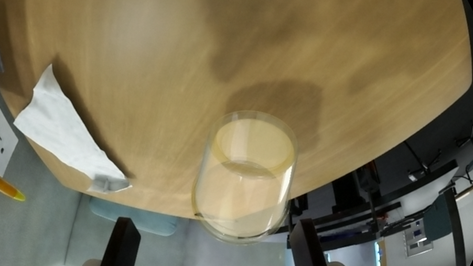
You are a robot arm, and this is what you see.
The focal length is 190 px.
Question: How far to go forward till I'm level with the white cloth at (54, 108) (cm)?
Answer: 6.6 centimeters

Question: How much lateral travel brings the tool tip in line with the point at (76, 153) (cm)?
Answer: 17.5 centimeters to the left

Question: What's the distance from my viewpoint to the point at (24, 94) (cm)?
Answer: 12.7 centimeters

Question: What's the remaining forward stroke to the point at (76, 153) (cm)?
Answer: 9.0 centimeters

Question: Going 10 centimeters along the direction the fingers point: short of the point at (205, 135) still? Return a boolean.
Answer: False

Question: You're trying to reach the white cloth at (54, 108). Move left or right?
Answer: Left

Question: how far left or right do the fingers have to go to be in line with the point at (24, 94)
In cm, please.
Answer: 19.9 centimeters to the left

